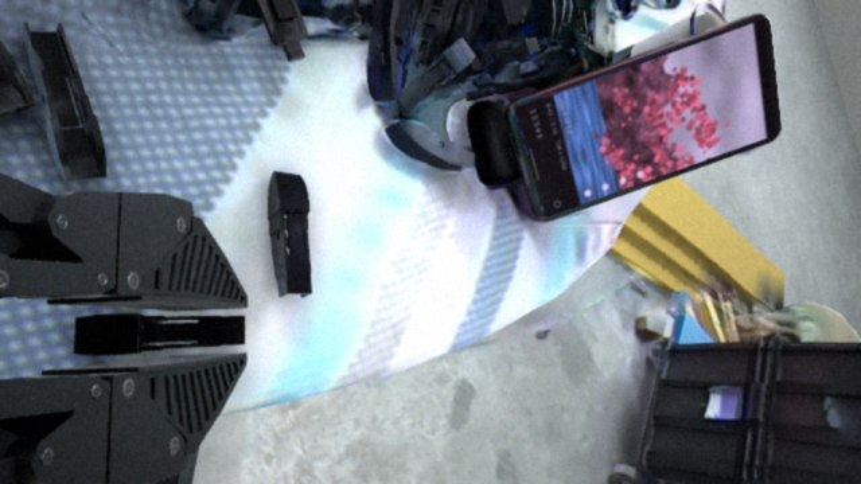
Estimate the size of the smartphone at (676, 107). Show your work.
Physical size ≈ 15.6 cm
Edge pixels: (517, 165), (776, 72)
Size in pixels = √((776 - 517)² + (165 - 72)²) = 275 px
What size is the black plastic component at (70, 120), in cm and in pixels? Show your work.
Physical size ≈ 5.4 cm
Edge pixels: (48, 32), (85, 179)
Size in pixels = √((85 - 48)² + (179 - 32)²) = 152 px
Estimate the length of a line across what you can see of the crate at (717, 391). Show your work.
Physical size ≈ 30.1 cm
Edge pixels: (655, 401), (770, 417)
Size in pixels = √((770 - 655)² + (417 - 401)²) = 116 px
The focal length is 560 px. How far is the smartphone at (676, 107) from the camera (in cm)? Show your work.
Distance from the camera = focal length · physical size / size in pixels = 560 · 15.6 / 275 = 31.8 cm
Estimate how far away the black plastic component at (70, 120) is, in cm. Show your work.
Distance from the camera = focal length · physical size / size in pixels = 560 · 5.4 / 152 = 19.9 cm
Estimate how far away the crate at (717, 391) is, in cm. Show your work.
Distance from the camera = focal length · physical size / size in pixels = 560 · 30.1 / 116 = 145.3 cm
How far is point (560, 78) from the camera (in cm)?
37.4
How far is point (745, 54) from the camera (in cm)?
31.7
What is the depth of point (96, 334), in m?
0.185
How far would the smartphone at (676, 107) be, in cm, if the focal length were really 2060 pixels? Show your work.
Distance from the camera = focal length · physical size / size in pixels = 2060 · 15.6 / 275 = 116.9 cm
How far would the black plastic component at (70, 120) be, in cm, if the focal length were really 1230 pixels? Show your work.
Distance from the camera = focal length · physical size / size in pixels = 1230 · 5.4 / 152 = 43.7 cm
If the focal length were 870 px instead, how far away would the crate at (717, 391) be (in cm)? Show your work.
Distance from the camera = focal length · physical size / size in pixels = 870 · 30.1 / 116 = 225.8 cm
